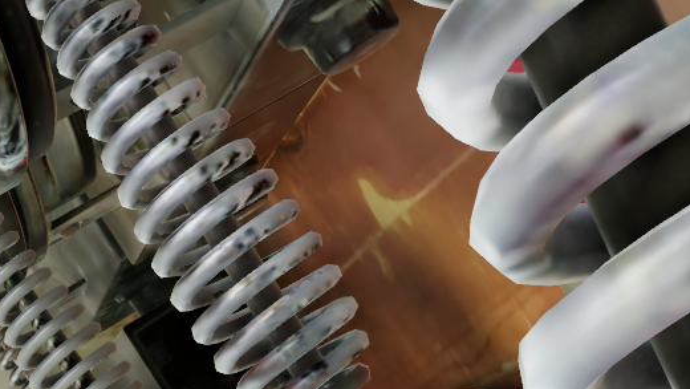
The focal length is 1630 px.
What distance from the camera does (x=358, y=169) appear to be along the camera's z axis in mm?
891

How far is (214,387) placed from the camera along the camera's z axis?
3.563ft

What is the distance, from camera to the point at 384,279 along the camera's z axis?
94.2 centimetres

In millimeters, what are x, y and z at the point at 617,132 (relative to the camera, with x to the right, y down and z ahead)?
(13, -3, 77)

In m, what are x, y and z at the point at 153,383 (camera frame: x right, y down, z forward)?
(-0.128, 0.126, 1.087)

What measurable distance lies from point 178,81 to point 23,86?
0.609ft

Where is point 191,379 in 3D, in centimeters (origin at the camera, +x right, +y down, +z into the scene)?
(-10.2, 12.3, 108.3)

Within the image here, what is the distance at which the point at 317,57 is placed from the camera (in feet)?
2.137

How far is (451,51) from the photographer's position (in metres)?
0.083

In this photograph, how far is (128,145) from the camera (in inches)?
13.39

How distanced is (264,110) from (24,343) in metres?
0.234

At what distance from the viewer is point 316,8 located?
63.6 cm

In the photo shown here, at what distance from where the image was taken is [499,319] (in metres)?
0.838

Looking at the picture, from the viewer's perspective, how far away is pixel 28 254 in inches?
22.79
